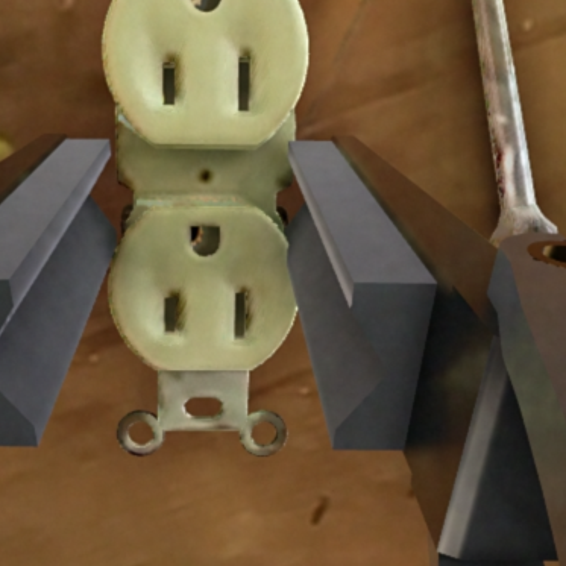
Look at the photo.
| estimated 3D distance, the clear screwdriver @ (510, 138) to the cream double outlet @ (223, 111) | 6.3 cm |
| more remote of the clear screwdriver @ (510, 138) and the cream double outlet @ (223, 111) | The clear screwdriver |
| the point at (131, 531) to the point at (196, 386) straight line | 5.0 cm |
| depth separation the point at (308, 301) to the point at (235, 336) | 2.6 cm |
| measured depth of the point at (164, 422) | 11.6 cm |
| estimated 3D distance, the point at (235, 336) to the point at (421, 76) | 7.0 cm |
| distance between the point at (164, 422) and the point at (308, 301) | 4.5 cm |
